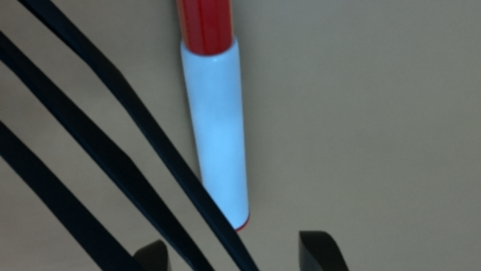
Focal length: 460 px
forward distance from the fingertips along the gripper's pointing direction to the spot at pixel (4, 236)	5 cm.
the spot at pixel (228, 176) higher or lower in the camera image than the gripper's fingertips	Higher.
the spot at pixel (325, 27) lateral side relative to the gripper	Right.
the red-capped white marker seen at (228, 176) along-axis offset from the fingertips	4 cm.
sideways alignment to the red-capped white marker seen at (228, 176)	Left: 1 cm.
